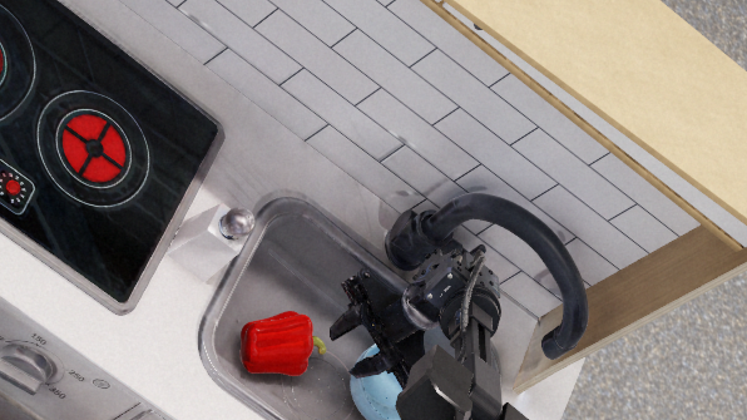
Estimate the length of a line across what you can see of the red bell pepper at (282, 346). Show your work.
True span ≈ 5.1 cm
Edges: (282, 312), (282, 373)
Apparent span = 373 - 312 = 61 px
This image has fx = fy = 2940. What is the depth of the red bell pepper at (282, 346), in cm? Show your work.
Distance = focal length · true span / apparent span = 2940 · 5.1 / 61 = 245.8 cm
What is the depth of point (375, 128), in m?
2.432
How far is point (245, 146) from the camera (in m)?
2.435
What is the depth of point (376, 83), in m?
2.387
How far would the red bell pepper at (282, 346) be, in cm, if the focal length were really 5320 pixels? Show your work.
Distance = focal length · true span / apparent span = 5320 · 5.1 / 61 = 444.8 cm
